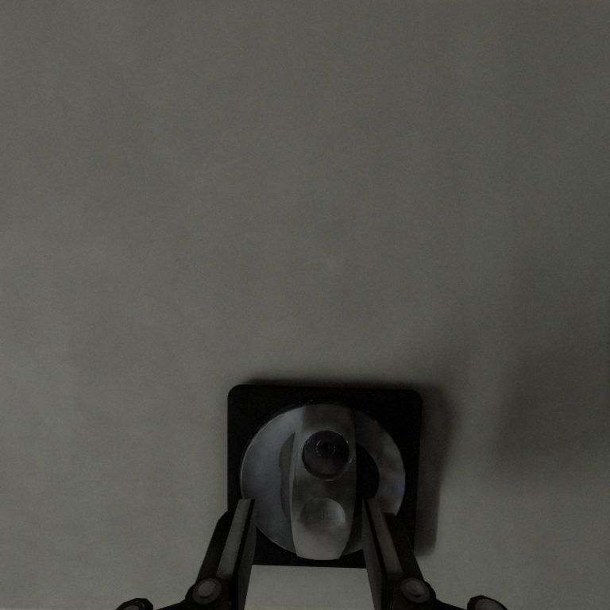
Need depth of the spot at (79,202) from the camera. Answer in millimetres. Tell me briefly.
150 mm or so.
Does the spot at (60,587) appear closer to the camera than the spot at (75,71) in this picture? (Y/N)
N
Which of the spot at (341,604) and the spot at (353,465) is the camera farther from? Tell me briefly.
It would be the spot at (341,604).
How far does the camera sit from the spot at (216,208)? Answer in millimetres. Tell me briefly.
I'd estimate 150 mm.
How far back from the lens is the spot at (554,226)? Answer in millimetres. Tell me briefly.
The depth is 149 mm.
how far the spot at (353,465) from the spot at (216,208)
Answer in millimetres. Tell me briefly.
Straight line: 124 mm.
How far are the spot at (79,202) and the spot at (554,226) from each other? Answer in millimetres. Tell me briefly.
I'd say 205 mm.
